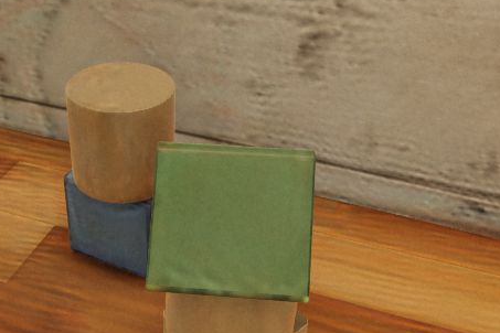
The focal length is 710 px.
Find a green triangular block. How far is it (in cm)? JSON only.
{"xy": [226, 248], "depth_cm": 12.7}
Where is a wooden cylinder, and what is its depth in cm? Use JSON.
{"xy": [102, 149], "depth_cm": 18.4}
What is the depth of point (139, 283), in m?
0.212
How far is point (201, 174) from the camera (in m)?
0.130
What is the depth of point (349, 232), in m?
0.232
